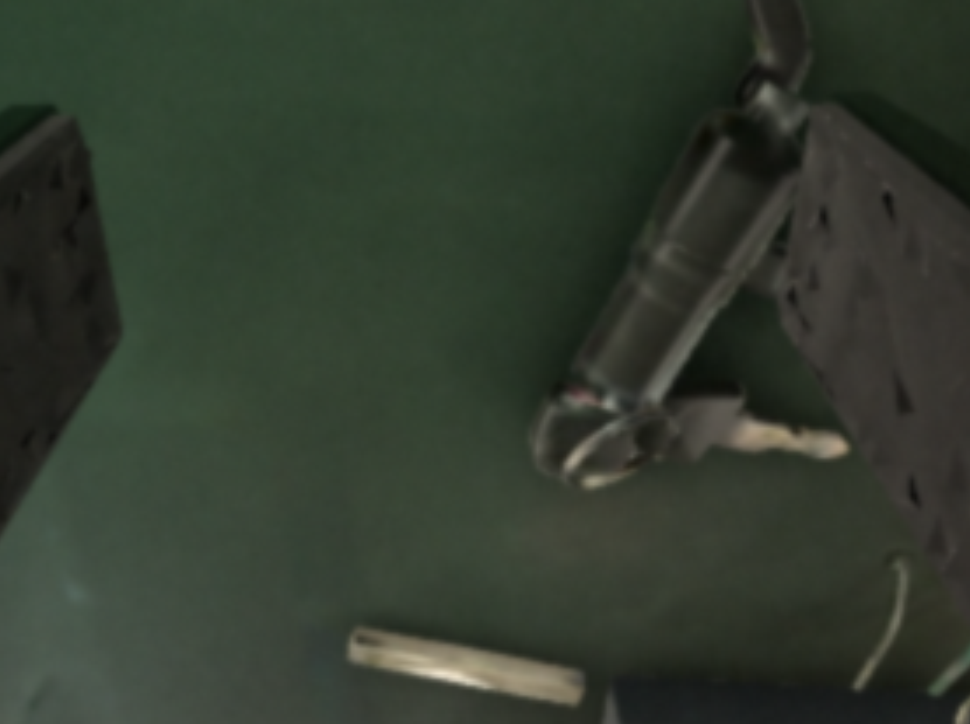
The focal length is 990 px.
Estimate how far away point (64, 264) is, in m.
0.08
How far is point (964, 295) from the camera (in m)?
0.06
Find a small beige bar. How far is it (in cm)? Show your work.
Position in the image: (509, 676)
Edges: (350, 643), (584, 688)
Size in the image = √((584 − 350)² + (688 − 643)²) = 238 px
Real size ≈ 5.8 cm
Distance from the camera = focal length × real size ÷ size in the image = 990 × 5.8 ÷ 238 = 24.1 cm
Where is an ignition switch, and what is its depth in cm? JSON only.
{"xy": [751, 194], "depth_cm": 16.4}
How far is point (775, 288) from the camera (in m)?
0.18
